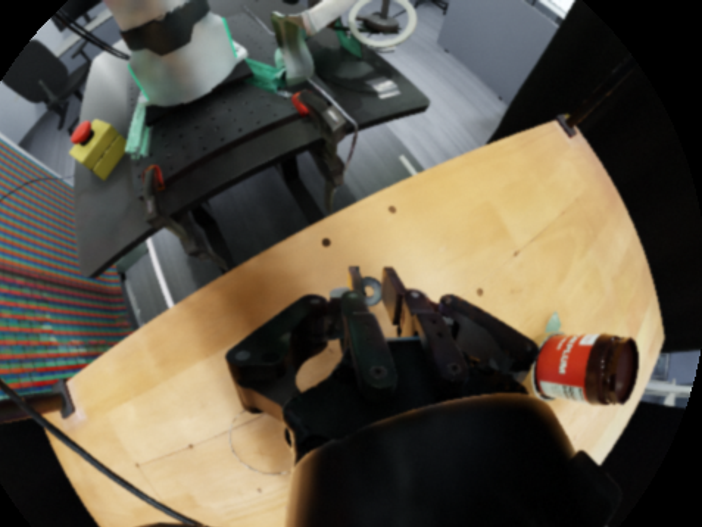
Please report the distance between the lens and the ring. 0.226 metres
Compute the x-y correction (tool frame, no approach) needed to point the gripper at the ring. 0.046 metres right, then 0.288 metres up
